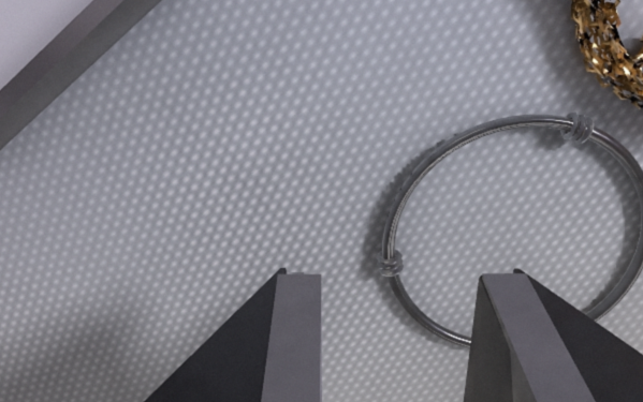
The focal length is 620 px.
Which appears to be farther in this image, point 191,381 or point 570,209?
point 570,209

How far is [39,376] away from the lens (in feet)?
0.468

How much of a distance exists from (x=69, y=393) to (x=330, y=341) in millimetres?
63

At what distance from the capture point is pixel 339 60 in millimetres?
111

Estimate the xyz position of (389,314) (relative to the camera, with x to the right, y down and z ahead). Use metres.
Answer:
(0.015, 0.025, 0.135)

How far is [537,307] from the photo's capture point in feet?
0.256

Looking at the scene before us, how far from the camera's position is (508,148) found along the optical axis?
0.118m

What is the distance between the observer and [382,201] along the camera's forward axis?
0.404 ft

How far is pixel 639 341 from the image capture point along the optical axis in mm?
138

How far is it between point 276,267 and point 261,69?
4.2 cm

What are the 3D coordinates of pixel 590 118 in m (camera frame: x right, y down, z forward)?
(0.049, -0.015, 0.112)

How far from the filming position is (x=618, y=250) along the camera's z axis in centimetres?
12.8

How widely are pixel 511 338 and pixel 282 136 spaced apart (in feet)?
0.200

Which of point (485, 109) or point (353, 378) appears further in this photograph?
point (353, 378)

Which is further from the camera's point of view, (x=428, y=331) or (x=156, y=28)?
(x=428, y=331)

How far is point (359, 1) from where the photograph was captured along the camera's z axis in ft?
0.351

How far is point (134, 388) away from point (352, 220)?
0.217 feet
